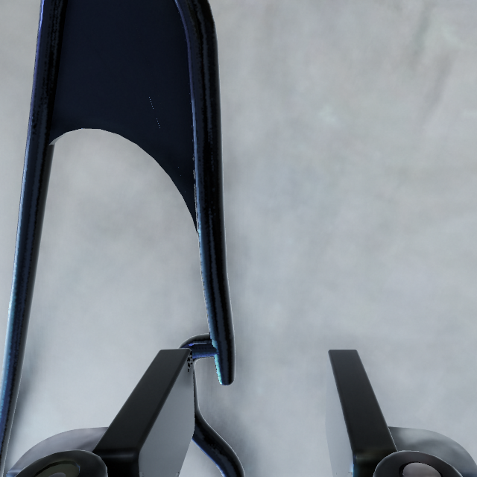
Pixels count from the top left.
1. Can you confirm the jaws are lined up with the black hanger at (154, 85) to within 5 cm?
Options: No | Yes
No
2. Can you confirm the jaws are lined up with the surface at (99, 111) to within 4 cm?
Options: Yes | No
No
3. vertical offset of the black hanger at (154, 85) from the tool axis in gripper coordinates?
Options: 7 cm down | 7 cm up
7 cm up
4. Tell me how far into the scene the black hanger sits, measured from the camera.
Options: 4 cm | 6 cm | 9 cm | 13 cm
9 cm
